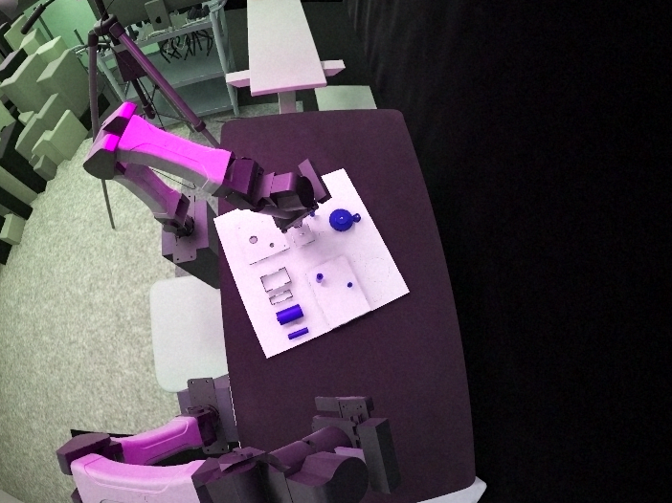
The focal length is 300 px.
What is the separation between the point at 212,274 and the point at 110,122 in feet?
2.31

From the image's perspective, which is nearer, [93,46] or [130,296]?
[93,46]

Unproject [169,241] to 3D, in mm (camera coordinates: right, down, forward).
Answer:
(-450, -27, 725)

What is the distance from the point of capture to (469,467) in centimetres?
60.9

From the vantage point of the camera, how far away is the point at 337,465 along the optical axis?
0.755 feet

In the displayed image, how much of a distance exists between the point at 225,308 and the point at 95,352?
1.29m

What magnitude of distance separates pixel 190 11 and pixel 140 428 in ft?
7.12

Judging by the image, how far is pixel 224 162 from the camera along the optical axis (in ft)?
1.46

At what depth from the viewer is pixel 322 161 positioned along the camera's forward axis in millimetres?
831

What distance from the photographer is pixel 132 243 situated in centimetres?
144.5

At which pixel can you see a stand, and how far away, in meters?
(154, 75), 0.666 meters

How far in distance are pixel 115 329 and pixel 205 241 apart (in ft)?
3.71

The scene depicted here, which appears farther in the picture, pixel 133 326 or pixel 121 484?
pixel 133 326

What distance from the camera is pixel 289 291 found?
70.5cm

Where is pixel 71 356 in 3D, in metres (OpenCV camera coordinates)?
(-1.567, 0.625, 1.203)

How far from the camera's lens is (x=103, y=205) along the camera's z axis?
1.49 m

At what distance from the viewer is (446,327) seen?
721mm

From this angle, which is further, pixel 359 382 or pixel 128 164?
pixel 359 382
